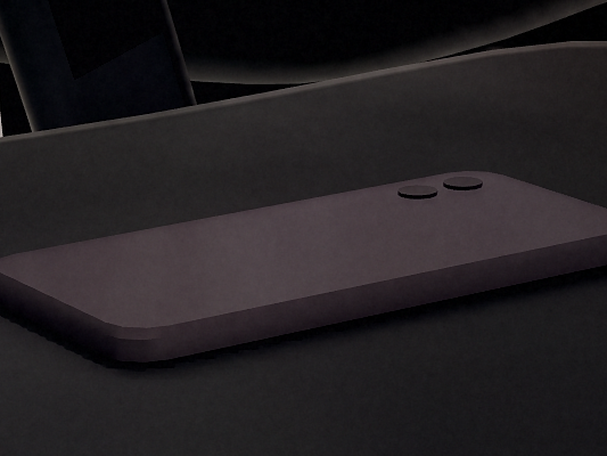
### depth check: the phone located at 160,310 vs the spot at pixel 281,86, which is farther
The spot at pixel 281,86

### How long would a straight line from the spot at pixel 468,422 to the phone located at 160,310 be?
3.2 inches

### the depth at the spot at pixel 15,284?
26.0 inches

### If you measured from the camera, how much farther would the spot at pixel 357,48 be than the spot at pixel 491,59?
9.8 inches

### Depth to the spot at pixel 231,55, please.
46.1 inches

